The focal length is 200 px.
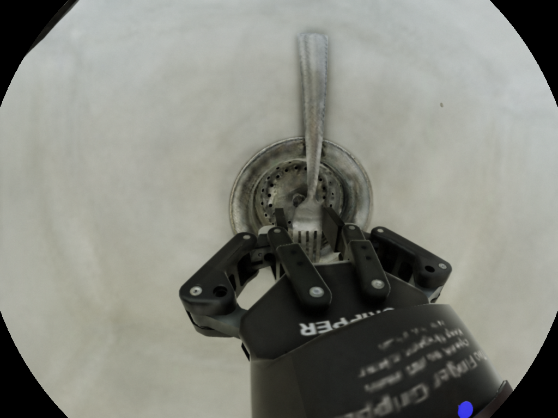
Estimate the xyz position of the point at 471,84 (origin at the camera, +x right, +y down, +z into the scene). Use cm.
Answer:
(19.4, -12.6, 11.2)

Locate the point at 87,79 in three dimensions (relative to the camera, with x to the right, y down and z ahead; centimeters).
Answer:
(-17.0, -11.6, 9.7)

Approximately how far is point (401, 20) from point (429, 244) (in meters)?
0.212

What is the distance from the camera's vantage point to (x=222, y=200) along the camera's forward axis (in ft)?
0.496

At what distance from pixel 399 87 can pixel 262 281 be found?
0.674 feet

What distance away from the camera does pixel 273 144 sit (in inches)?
5.43

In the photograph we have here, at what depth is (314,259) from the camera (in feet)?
0.583

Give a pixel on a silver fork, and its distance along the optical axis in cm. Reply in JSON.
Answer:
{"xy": [317, 78], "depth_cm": 11.8}

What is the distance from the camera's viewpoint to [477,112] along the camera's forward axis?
12.7cm

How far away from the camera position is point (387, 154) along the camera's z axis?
0.145 metres

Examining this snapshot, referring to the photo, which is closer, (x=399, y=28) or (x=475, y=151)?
(x=399, y=28)

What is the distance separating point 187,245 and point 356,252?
0.134m

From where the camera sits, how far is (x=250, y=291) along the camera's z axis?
18.1 centimetres

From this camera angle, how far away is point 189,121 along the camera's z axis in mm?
127

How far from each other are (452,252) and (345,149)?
19.1 cm

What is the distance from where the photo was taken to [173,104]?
121 millimetres

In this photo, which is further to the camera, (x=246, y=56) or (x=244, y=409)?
(x=244, y=409)

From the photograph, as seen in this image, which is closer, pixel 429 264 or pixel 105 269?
pixel 429 264
